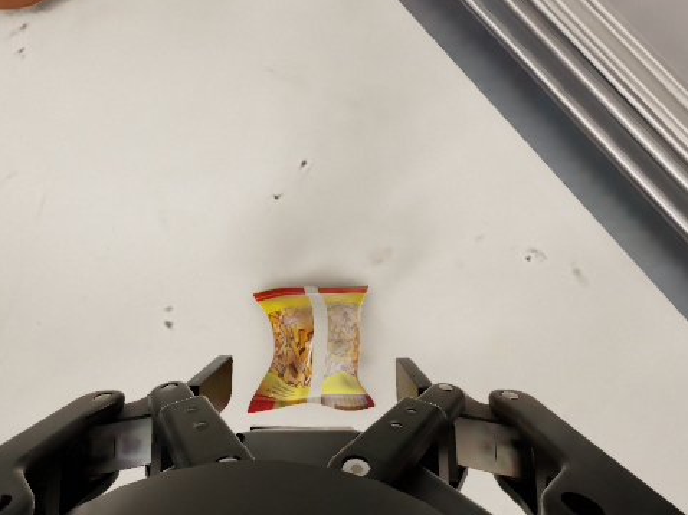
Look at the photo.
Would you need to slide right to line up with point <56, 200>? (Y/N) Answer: N
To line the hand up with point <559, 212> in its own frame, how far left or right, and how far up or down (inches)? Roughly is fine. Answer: Right: 8 in and up: 4 in
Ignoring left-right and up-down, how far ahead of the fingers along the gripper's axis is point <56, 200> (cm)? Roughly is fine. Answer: 7 cm
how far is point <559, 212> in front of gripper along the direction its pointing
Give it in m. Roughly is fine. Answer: 0.06 m
